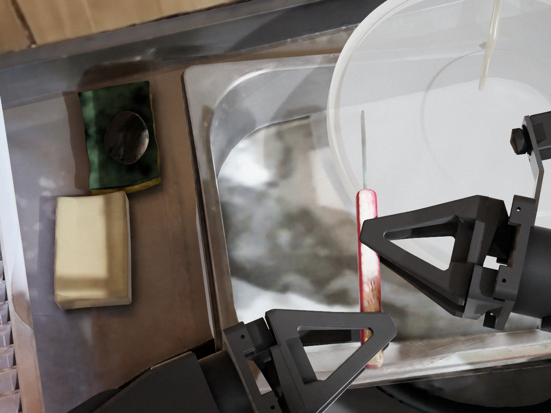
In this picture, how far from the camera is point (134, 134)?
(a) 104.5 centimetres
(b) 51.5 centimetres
a
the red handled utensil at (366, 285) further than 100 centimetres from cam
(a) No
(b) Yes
a
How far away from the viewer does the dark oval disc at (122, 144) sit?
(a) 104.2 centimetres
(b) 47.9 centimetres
a
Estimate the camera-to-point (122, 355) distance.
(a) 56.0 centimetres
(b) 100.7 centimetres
b
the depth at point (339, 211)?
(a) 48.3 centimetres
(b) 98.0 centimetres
b
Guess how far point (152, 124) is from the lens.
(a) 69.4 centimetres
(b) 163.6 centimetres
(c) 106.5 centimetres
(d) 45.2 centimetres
c
